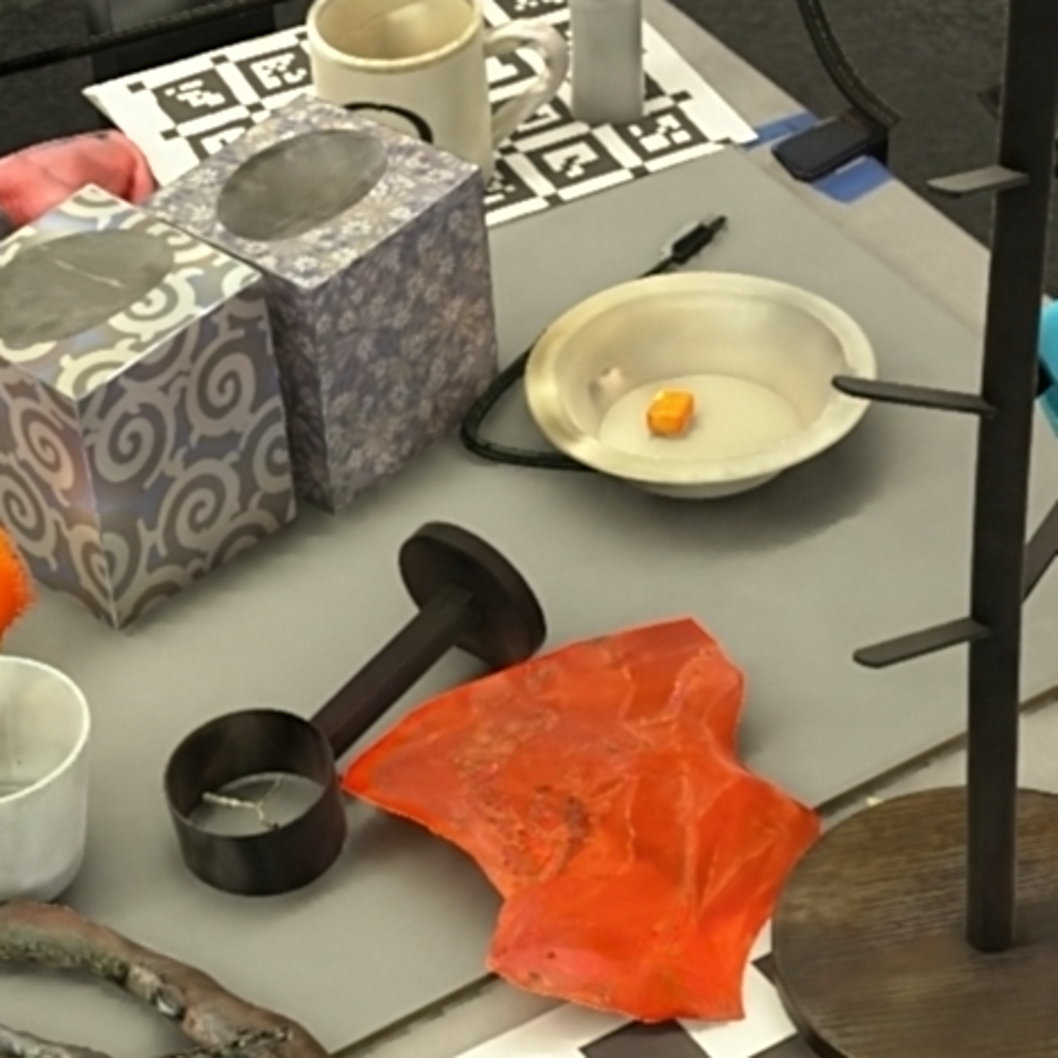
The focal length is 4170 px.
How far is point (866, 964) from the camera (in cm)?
161.0
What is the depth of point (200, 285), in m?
1.802
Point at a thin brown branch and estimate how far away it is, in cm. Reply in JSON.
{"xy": [193, 989], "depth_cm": 162.1}
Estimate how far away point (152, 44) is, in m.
2.521
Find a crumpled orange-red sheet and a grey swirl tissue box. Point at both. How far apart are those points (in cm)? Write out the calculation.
Crumpled orange-red sheet: pixel (568, 803), depth ≈ 167.5 cm
Grey swirl tissue box: pixel (141, 347), depth ≈ 177.2 cm
Difference in the image plane ≈ 25.1 cm
Depth difference = 177.2 - 167.5 = 9.7 cm
Straight-line distance = √(difference in the image plane² + depth difference²) = √(25.1² + 9.7²) = 26.9 cm
